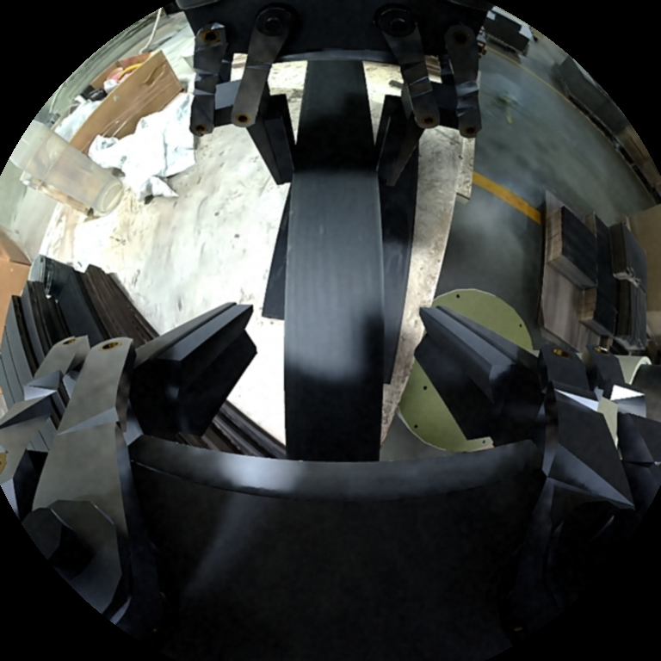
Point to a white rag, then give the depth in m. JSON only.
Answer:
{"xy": [139, 156], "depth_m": 0.242}

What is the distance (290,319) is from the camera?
11.9cm

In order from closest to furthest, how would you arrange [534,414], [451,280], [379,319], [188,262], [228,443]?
[534,414], [379,319], [228,443], [188,262], [451,280]

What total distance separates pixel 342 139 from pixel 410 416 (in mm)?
773

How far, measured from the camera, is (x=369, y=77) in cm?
29.8

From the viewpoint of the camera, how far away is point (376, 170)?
4.80 inches

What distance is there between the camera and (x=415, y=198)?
0.26 metres

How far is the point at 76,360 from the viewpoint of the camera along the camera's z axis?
0.03 metres

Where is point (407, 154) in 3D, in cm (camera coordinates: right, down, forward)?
(3.9, -8.9, 10.1)

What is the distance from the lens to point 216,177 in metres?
0.28

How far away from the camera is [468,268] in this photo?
1.11 meters

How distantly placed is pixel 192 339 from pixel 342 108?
0.566ft

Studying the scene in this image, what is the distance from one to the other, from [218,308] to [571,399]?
4.00 inches

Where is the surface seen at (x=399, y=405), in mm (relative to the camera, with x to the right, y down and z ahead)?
(217, 235, 742)

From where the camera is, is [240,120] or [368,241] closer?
[240,120]

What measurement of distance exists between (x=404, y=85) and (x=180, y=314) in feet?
1.03

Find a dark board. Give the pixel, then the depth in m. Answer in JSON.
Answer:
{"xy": [107, 324], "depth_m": 0.200}

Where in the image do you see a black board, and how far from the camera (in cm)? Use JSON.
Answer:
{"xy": [348, 349], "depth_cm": 11.9}

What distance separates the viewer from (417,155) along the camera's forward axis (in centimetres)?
26.0

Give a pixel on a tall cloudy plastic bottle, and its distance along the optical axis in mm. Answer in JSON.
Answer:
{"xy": [100, 188], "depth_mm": 228}

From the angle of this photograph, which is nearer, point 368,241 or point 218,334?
point 218,334
